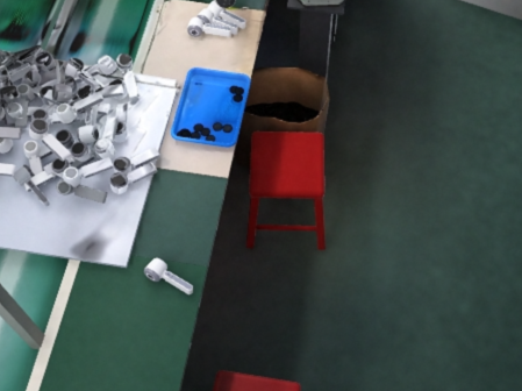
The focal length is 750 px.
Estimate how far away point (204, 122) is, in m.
2.76
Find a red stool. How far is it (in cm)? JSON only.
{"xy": [284, 169], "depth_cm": 300.8}
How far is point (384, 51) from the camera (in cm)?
391.1
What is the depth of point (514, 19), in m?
4.03
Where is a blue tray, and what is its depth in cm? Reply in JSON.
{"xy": [201, 100], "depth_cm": 281.2}
